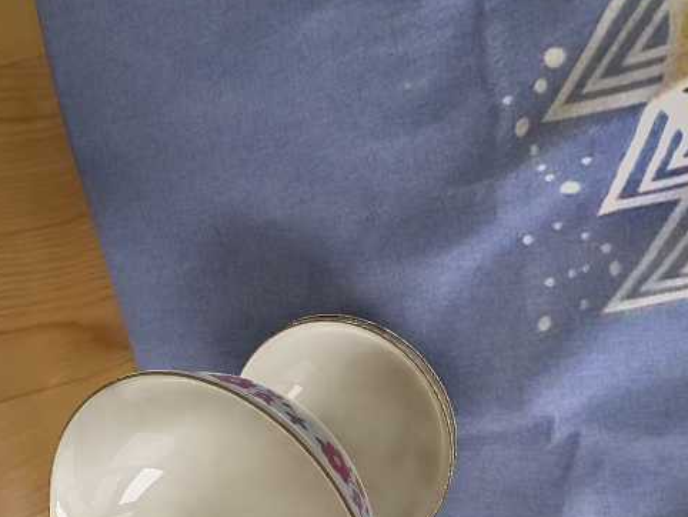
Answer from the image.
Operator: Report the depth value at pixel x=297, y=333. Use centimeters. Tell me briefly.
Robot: I'd estimate 18.8 centimeters.
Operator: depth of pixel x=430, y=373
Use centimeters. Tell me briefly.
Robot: Estimated at 17.1 centimeters.
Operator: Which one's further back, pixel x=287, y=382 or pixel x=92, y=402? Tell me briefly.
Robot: Looks like pixel x=287, y=382.
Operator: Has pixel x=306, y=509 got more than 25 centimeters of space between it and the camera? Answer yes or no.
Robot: No
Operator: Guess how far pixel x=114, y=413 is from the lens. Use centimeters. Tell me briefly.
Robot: Roughly 12.6 centimeters.
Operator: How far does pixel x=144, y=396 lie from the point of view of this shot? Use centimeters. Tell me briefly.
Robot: 12.6 centimeters or so.
